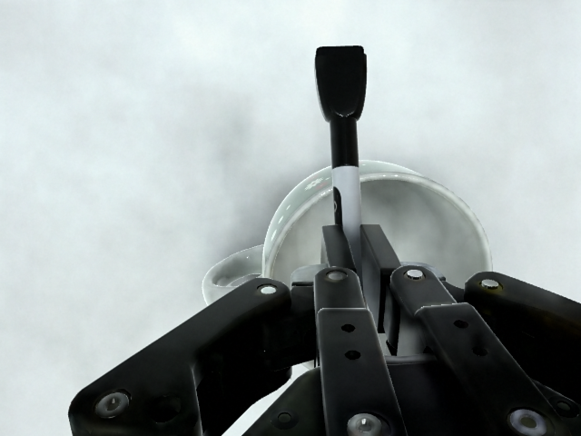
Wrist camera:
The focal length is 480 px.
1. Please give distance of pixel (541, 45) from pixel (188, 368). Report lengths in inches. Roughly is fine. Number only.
12
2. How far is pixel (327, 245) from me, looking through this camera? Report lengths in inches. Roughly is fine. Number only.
6
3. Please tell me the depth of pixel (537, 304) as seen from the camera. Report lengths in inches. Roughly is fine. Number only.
5
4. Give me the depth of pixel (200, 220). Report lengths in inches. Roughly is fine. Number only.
13
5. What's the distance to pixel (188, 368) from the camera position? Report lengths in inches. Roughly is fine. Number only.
4
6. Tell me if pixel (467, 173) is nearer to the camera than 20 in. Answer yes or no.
Yes.
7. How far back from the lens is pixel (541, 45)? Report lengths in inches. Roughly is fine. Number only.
12
